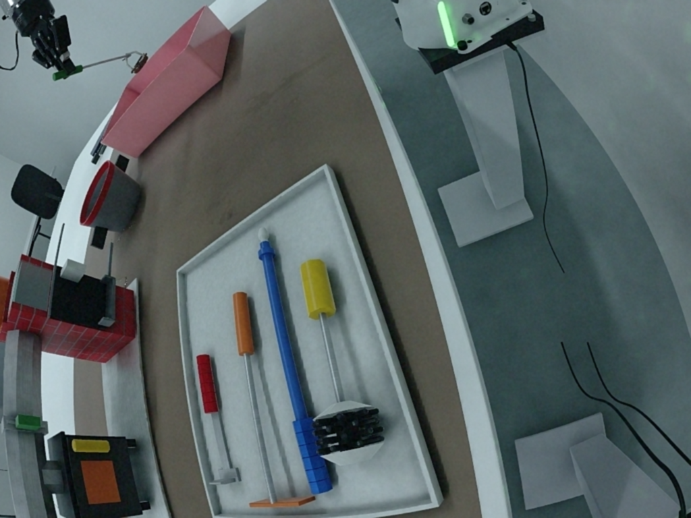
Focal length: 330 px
From the lens, pixel [243, 268] is about 32.7 cm away.
Measured from the camera, the brush at [337, 416] is 18.4 cm away.
Seen from the camera, the pink box at [179, 65] lies further off than the rake at [242, 336] by about 18.9 cm.
Seen from the camera, the bucket at [108, 202] lies at a depth of 49.6 cm.
Of the long blue rod at [308, 438] and the toy furnace at [125, 470], the one with the larger depth is the toy furnace.
The range offset of pixel [560, 181] beyond pixel [432, 44] is 45.8 cm.
